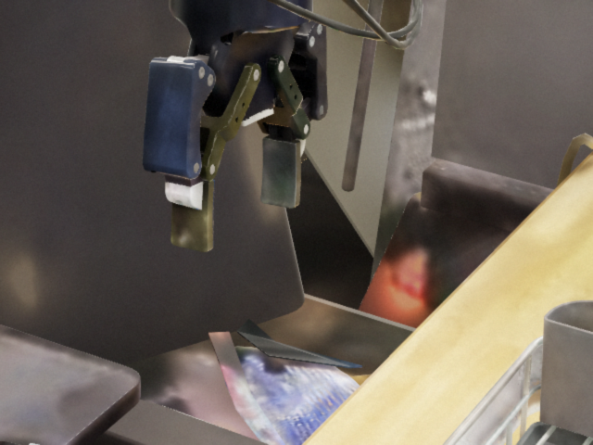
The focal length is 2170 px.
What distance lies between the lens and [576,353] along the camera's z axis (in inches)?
62.90

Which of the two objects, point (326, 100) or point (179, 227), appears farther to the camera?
point (326, 100)

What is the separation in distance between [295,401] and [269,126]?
89.7cm

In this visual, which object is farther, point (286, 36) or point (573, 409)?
point (573, 409)

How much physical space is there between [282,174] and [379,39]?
0.482 feet

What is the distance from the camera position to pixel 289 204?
3.914ft

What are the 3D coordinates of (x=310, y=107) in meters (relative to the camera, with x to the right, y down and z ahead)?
(0.008, -0.063, 1.192)

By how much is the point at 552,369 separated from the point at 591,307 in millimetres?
56

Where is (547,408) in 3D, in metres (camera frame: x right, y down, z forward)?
(0.189, 0.140, 1.634)

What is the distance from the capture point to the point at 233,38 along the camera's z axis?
3.606 ft

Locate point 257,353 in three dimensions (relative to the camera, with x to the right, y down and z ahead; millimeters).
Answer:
(-38, 128, 2116)

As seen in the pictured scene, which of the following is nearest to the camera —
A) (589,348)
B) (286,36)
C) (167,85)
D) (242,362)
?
(167,85)

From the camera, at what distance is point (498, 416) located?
1.61 m

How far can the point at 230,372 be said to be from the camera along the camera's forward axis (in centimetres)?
202.8

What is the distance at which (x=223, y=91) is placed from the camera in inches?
43.43

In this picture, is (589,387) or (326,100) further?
(589,387)

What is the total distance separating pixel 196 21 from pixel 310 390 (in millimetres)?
1014

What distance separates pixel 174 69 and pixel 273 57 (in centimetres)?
8.2

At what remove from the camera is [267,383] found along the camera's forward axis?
2.08m

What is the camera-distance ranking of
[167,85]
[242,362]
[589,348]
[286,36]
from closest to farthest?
[167,85], [286,36], [589,348], [242,362]

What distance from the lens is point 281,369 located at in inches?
82.44

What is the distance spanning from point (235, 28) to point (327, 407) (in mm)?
1008

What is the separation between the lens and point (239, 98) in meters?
1.11
